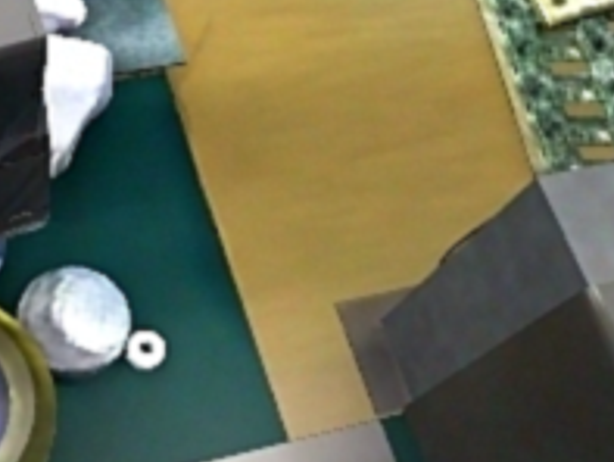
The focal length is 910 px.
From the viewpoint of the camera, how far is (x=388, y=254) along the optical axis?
429mm

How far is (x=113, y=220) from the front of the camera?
39.6 centimetres

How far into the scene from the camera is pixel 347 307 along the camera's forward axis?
1.338 feet

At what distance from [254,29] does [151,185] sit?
10.4cm

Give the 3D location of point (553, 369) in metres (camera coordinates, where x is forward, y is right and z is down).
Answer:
(0.307, 0.074, 0.044)

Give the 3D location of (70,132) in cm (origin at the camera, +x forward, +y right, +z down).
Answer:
(38.9, -10.3, -4.3)

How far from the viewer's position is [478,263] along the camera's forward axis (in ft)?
1.120

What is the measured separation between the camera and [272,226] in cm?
41.6

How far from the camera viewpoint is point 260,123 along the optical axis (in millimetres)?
440

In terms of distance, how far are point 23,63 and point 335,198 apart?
0.228 metres

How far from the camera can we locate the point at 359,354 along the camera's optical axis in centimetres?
39.9

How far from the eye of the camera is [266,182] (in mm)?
426

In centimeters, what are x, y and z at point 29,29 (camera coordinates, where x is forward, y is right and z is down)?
(21.9, -6.8, -5.0)

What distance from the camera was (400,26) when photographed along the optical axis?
1.617 ft
